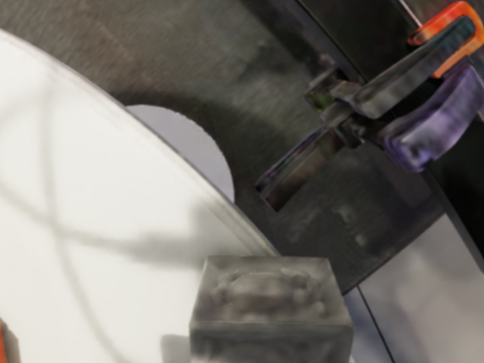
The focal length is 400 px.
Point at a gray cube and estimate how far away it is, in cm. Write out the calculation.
Pixel: (295, 355)
Edges: (189, 344), (352, 344)
Size in the image = 352 − 189 = 163 px
Physical size ≈ 5.4 cm
Depth = focal length × physical size / size in the image = 400 × 5.4 / 163 = 13.3 cm
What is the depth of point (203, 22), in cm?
108.7
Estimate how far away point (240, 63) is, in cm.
113.0
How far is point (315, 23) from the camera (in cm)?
20.4
